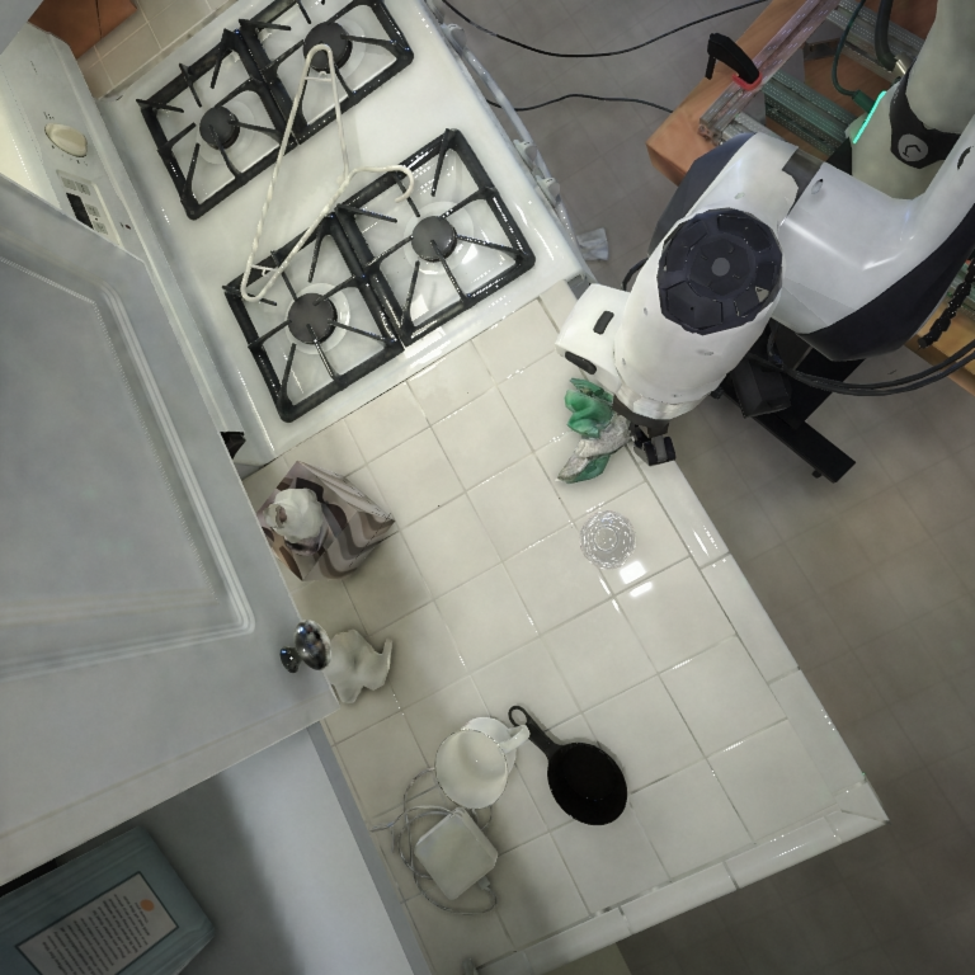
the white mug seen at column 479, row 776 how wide 87 millimetres.
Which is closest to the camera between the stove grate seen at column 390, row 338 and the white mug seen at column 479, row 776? The white mug.
